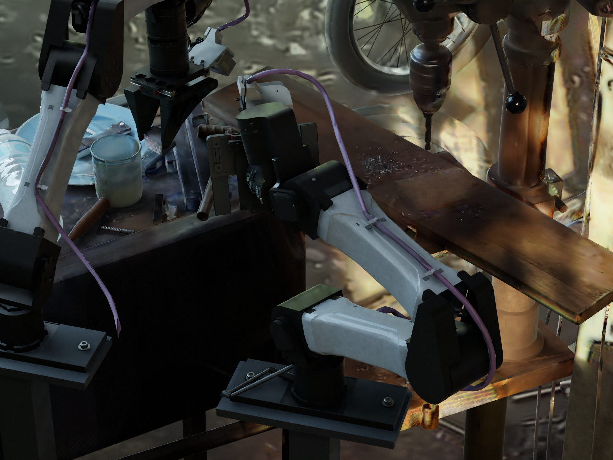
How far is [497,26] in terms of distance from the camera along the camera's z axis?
7.098ft

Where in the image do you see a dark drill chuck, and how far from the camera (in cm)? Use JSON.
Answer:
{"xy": [431, 87], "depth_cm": 225.5}

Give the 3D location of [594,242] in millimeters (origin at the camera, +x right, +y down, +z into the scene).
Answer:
(363, 16, 2303)

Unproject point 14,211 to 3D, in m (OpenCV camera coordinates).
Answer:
(-0.368, -0.023, 2.304)

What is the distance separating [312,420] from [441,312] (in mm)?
357

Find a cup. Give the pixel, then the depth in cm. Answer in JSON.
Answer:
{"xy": [125, 175], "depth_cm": 257.9}

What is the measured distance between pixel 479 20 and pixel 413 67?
0.135 metres

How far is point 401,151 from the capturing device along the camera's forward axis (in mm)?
2456

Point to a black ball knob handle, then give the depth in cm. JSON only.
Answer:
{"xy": [483, 6], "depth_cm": 213.2}

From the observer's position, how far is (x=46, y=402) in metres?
2.429

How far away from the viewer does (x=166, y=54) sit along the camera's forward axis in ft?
8.421

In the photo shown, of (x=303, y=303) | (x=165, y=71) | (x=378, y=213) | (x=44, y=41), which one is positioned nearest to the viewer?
(x=378, y=213)

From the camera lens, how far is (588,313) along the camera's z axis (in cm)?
220.3

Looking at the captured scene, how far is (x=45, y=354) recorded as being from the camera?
232.9cm

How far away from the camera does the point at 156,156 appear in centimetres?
268.7

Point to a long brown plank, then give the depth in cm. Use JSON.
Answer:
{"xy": [504, 238], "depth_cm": 230.5}

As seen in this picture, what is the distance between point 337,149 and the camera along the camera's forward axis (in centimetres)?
245.6

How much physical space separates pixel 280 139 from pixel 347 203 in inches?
4.55

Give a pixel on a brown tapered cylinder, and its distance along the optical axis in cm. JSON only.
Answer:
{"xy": [90, 220], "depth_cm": 256.4}

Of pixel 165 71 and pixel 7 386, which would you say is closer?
pixel 7 386

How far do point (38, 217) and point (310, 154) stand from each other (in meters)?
0.388

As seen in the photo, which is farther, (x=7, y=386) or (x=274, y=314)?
(x=7, y=386)
